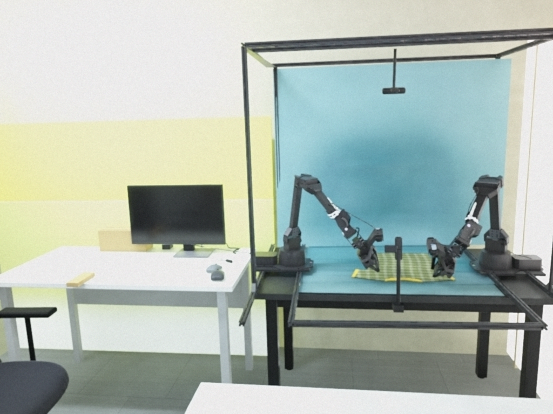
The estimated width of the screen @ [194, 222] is 0.5 metres.
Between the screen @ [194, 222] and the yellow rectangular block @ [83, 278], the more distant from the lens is the screen.
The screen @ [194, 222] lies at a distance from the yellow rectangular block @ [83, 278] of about 0.6 metres.
